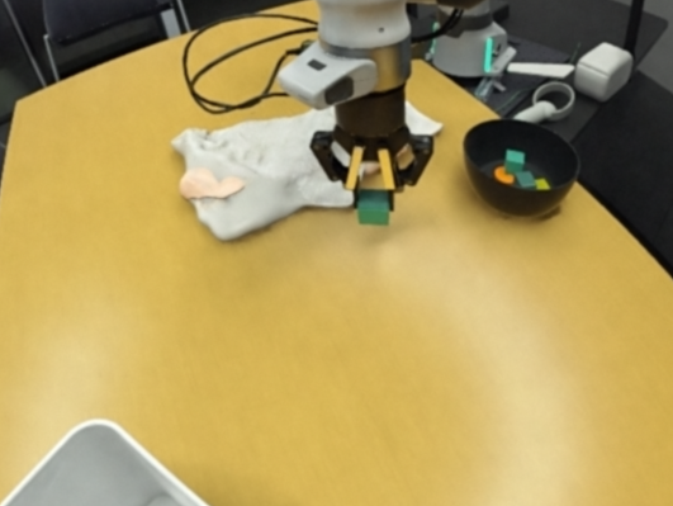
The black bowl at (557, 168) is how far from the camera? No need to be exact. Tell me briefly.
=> About 72 cm from the camera.
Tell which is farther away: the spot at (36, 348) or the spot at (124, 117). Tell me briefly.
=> The spot at (124, 117), I'd say.
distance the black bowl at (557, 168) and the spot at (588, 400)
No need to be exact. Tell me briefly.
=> About 37 cm, straight-line.
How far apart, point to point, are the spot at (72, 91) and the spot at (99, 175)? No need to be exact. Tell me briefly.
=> Close to 46 cm.
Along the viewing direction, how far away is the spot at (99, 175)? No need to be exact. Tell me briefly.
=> Somewhere near 84 cm.
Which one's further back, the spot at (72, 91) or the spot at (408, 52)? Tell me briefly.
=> Looks like the spot at (72, 91).
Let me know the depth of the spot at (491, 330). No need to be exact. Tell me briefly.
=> Roughly 56 cm from the viewpoint.
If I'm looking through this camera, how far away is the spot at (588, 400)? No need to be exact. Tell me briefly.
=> I'd estimate 49 cm.
